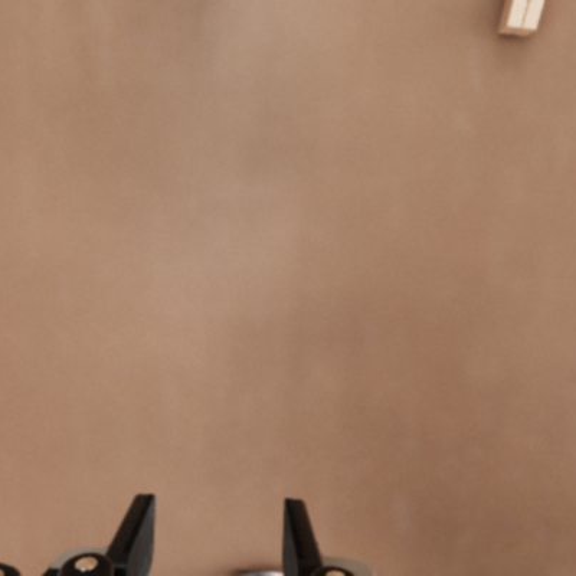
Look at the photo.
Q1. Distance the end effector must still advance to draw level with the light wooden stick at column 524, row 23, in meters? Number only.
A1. 0.089

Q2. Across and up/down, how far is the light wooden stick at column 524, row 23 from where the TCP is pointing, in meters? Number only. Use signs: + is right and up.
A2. 0.149, 0.208

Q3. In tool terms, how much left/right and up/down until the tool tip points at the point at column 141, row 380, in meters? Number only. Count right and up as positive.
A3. -0.061, 0.012

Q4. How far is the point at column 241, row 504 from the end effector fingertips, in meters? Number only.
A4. 0.198

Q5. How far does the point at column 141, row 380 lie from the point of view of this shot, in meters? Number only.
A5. 0.318

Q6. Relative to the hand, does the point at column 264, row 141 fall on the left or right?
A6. right

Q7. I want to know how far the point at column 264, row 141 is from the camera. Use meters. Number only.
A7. 0.273

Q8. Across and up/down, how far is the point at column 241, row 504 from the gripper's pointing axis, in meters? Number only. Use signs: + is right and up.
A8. 0.007, -0.078

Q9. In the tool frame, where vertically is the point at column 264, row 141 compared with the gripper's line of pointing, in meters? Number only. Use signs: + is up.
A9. 0.161

